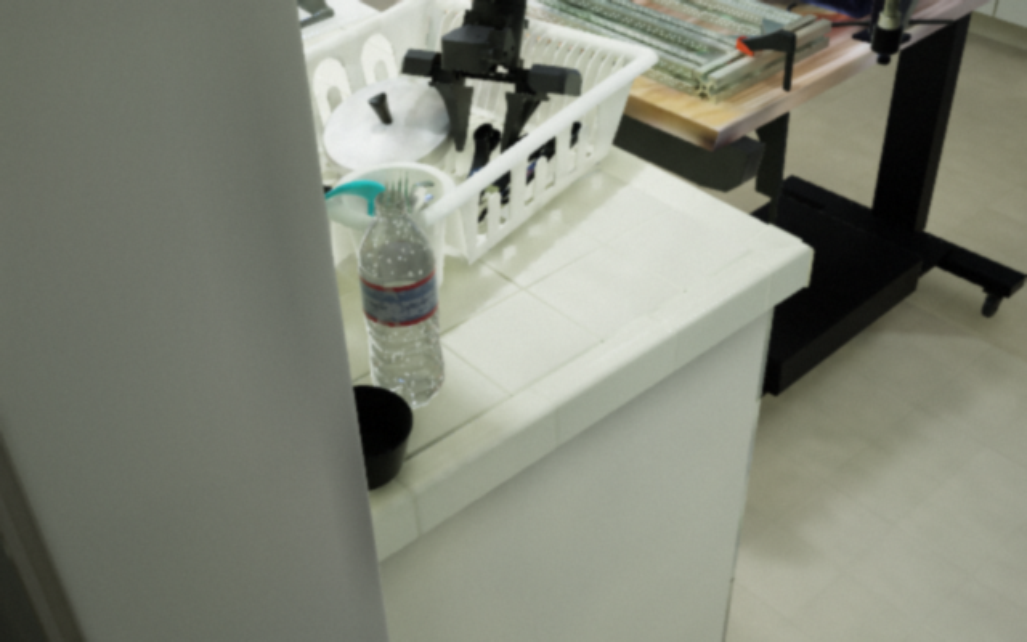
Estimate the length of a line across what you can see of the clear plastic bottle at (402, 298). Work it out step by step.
Actual size ≈ 6.3 cm
Edges: (361, 303), (439, 295)
Size in pixels = √((439 - 361)² + (303 - 295)²) = 78 px
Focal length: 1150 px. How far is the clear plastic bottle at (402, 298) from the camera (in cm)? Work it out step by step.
Distance from the camera = focal length · actual size / size in pixels = 1150 · 6.3 / 78 = 92.9 cm
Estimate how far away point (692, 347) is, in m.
1.09
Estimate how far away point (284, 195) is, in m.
0.52
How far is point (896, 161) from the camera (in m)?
2.54
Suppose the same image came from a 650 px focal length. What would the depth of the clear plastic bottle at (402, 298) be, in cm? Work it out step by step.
Distance from the camera = focal length · actual size / size in pixels = 650 · 6.3 / 78 = 52.5 cm
